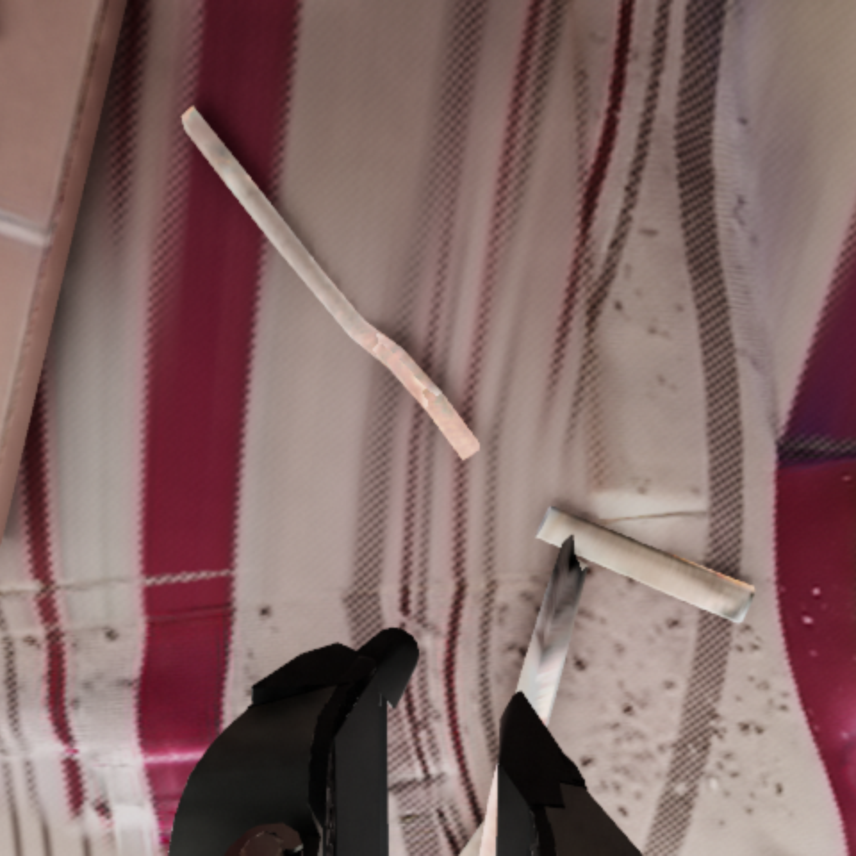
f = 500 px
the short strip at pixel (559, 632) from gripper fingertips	4.6 centimetres.
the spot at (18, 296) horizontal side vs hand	Left.
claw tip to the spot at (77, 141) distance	17.0 centimetres.
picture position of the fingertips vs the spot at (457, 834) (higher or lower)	Higher.
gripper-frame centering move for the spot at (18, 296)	Left 11.2 centimetres / up 10.0 centimetres.
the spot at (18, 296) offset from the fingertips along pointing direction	2.7 centimetres.
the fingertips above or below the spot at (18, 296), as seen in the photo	Below.
